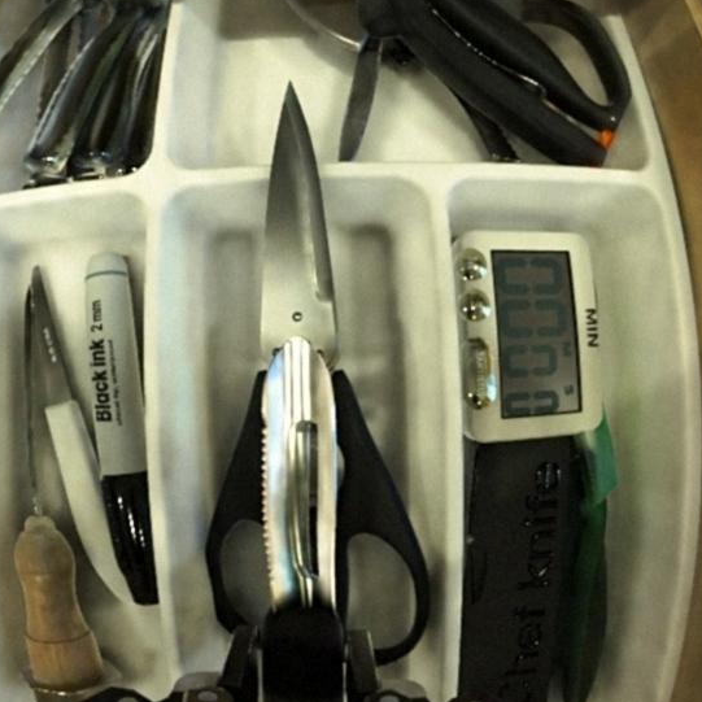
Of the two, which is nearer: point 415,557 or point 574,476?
point 415,557

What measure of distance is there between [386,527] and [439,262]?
0.084 m

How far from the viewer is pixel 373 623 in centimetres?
18.6

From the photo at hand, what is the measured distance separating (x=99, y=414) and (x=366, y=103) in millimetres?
158

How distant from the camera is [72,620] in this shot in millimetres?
158

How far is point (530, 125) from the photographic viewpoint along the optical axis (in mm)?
162

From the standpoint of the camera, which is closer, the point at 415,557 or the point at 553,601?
the point at 415,557

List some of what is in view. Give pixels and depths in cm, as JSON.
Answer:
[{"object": "black handled scissors", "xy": [293, 282], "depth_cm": 15.1}, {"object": "grey marker", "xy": [112, 347], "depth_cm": 17.1}]

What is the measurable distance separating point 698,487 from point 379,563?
4.97 inches

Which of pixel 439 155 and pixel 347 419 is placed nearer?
pixel 347 419

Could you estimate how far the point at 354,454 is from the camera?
0.152 metres

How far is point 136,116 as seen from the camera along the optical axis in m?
0.177

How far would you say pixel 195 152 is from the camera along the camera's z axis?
17.6 cm

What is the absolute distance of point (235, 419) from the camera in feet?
0.619

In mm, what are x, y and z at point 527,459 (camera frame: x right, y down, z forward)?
(69, 43, 186)

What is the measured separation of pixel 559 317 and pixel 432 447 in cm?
7.2

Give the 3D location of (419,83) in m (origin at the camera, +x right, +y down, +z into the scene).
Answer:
(0.032, -0.119, 0.201)

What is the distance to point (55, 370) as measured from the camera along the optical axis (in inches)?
7.17
